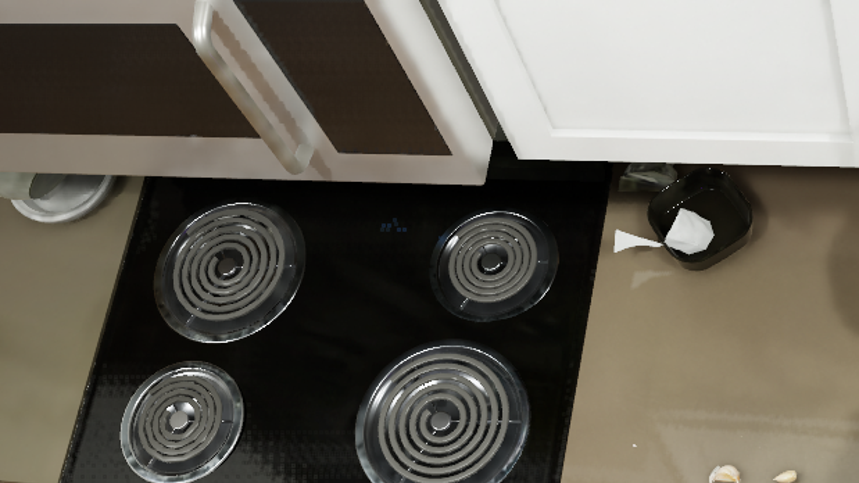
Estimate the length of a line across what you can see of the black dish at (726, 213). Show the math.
Real span ≈ 13.4 cm
Edge pixels: (663, 244), (742, 192)
Apparent span = √((742 - 663)² + (244 - 192)²) = 95 px
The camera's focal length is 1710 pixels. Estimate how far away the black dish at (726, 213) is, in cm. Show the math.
Distance from the camera = focal length · real span / apparent span = 1710 · 13.4 / 95 = 241.2 cm
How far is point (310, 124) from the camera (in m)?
1.905
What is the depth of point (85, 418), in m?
2.568
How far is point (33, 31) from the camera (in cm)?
181.1
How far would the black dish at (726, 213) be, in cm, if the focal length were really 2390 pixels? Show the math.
Distance from the camera = focal length · real span / apparent span = 2390 · 13.4 / 95 = 337.1 cm
